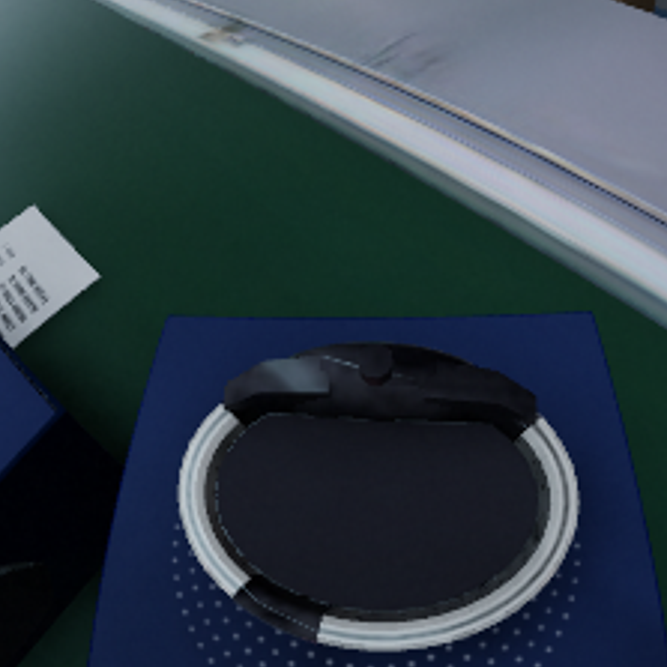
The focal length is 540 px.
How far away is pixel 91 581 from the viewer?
0.18 meters

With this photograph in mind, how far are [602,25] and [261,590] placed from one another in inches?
22.04

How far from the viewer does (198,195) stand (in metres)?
0.31

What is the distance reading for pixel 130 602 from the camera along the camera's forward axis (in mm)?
109

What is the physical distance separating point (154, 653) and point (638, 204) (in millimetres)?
299

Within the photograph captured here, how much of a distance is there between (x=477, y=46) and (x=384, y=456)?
422 mm

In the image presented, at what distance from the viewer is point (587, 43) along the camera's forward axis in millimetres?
400

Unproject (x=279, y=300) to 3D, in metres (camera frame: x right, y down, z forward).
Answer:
(-0.026, -0.015, 0.258)

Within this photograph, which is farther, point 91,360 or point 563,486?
point 91,360

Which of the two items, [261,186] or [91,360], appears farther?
[261,186]

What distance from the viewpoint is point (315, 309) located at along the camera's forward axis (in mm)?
252

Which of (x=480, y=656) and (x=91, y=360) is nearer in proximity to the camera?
(x=480, y=656)

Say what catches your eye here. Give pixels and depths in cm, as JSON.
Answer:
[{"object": "watch", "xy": [414, 489], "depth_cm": 9.2}]

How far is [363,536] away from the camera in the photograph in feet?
0.30

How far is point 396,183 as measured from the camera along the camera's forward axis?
30.1cm

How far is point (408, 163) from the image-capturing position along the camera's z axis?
305 millimetres

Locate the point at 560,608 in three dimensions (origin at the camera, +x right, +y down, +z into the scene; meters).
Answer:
(0.045, 0.061, 0.098)

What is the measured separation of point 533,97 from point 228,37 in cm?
28.5
